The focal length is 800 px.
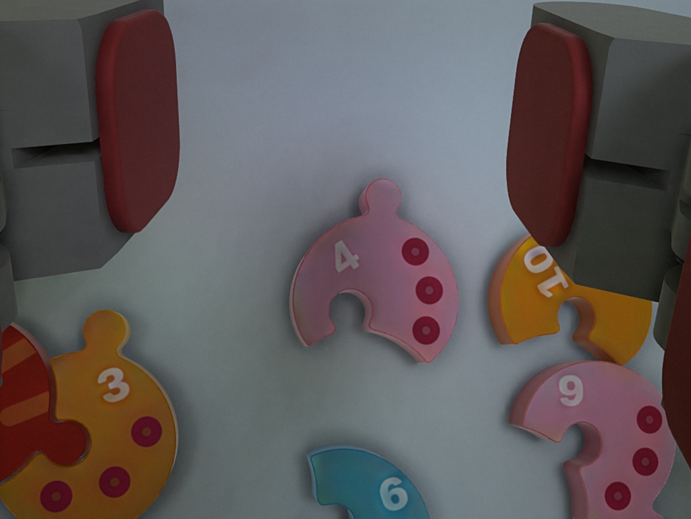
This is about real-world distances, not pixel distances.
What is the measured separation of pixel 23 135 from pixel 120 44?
0.018 metres

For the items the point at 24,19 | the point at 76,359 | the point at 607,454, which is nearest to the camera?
the point at 24,19

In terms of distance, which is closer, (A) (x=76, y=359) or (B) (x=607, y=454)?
(A) (x=76, y=359)

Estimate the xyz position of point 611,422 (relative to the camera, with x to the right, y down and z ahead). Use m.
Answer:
(0.082, 0.050, 0.248)

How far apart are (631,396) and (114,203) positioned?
190mm

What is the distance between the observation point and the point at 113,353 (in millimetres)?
229

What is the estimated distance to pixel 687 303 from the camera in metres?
0.076

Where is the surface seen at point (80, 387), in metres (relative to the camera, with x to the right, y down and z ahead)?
(-0.075, 0.036, 0.226)

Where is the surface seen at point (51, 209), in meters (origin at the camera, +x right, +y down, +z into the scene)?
(-0.039, -0.007, 0.108)

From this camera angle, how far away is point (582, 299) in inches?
9.93

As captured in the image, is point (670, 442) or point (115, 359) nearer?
point (115, 359)

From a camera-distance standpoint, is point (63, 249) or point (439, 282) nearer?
point (63, 249)

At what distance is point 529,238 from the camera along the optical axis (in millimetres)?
251

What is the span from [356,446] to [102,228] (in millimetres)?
153

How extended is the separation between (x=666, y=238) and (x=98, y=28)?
3.15 inches

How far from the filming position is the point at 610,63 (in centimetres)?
10.1

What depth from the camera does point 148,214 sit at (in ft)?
0.407

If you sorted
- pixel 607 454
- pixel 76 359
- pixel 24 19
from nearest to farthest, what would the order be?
1. pixel 24 19
2. pixel 76 359
3. pixel 607 454

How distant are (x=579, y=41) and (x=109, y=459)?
17.4 cm

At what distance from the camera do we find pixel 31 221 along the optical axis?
0.107 meters

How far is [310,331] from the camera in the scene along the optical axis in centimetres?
23.8

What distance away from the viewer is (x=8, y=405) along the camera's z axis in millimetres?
223
